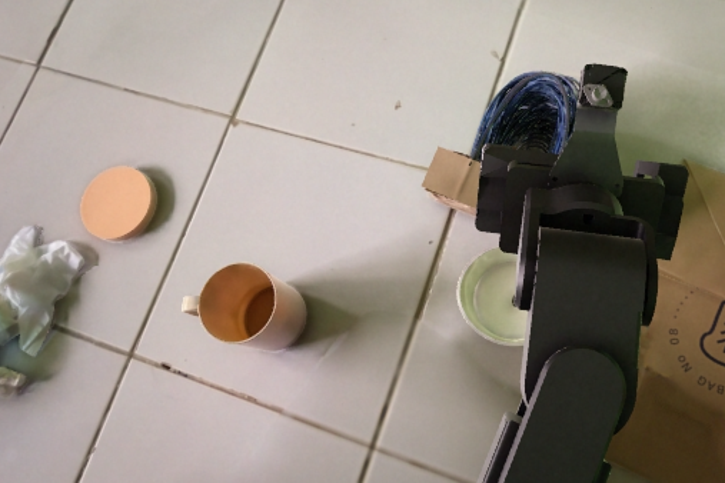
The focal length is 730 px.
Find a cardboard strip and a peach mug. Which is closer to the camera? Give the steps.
Cardboard strip: at (464, 189), depth ≈ 74.2 cm
Peach mug: at (239, 309), depth ≈ 81.9 cm
Compare the depths: 74.2 < 81.9
Answer: cardboard strip
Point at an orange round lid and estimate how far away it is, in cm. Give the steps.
Location: (125, 209)
Opposite edges: (90, 232), (146, 175)
Size in pixels = sqrt((146 - 90)^2 + (232 - 175)^2) = 80 px
Real size ≈ 9.4 cm
Depth = focal length * real size / size in pixels = 730 * 9.4 / 80 = 85.8 cm
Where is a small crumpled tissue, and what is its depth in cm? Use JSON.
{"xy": [7, 380], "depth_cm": 84.1}
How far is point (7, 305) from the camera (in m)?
0.859
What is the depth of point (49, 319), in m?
0.866
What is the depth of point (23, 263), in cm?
87.9
